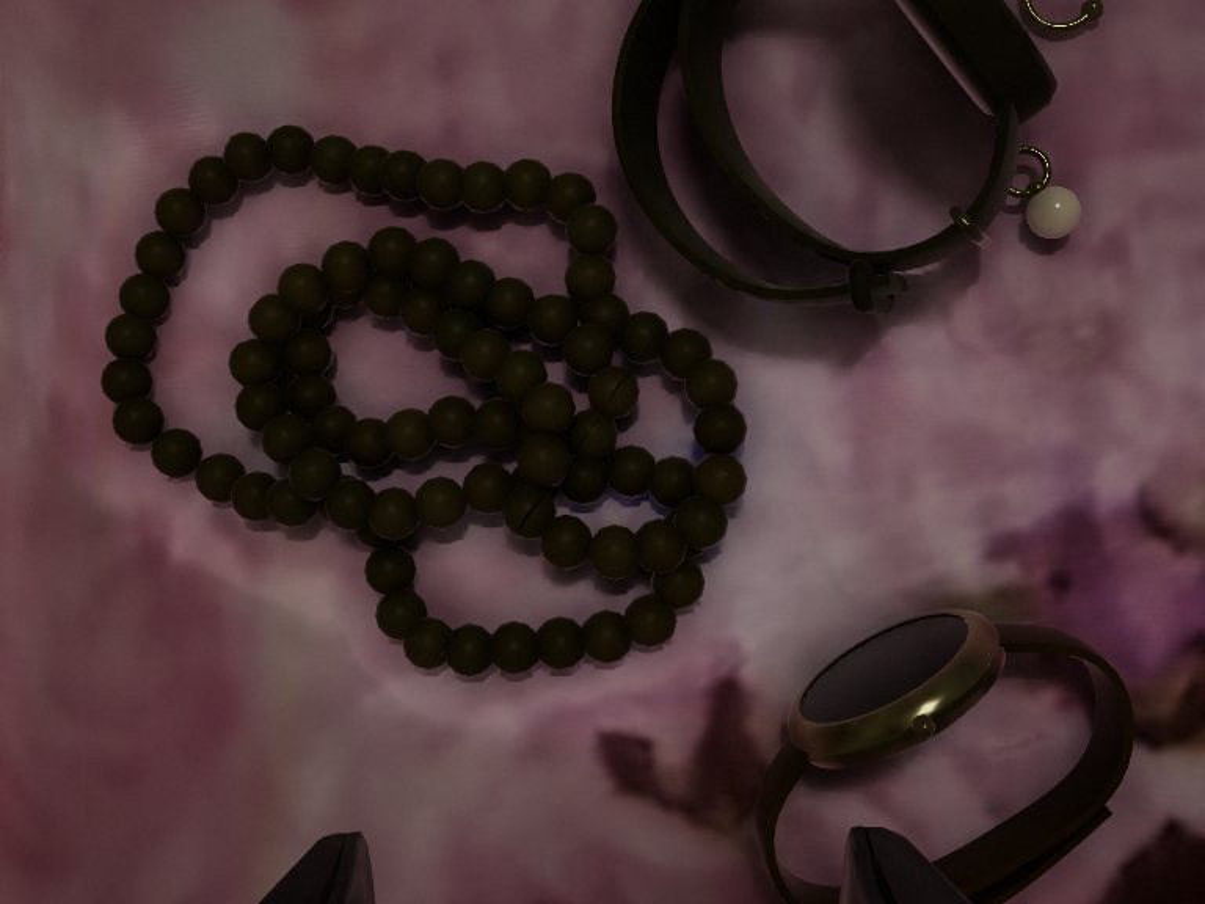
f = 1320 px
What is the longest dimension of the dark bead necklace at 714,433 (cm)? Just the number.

11.2

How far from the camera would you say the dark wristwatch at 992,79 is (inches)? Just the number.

7.2

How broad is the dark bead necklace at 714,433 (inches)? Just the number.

2.8

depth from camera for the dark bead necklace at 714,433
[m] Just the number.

0.207

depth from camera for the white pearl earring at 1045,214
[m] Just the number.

0.205

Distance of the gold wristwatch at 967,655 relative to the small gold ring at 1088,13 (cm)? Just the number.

10.5

